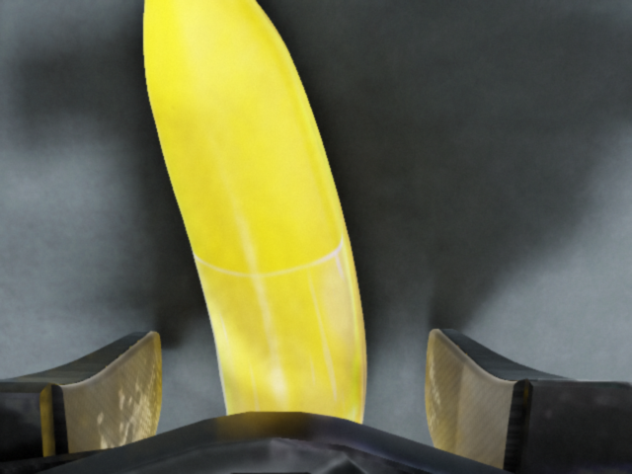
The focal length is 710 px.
| the yellow banana located at (x=283, y=178) depth (from camera) | 134 mm |
| the surface at (x=35, y=139) depth (from camera) | 163 mm |
| the surface at (x=114, y=333) depth (from camera) | 185 mm |
| the surface at (x=452, y=105) depth (from camera) | 161 mm |
| the surface at (x=72, y=445) depth (from camera) | 111 mm |
| the surface at (x=142, y=429) depth (from camera) | 157 mm |
| camera range to the surface at (x=95, y=356) | 144 mm |
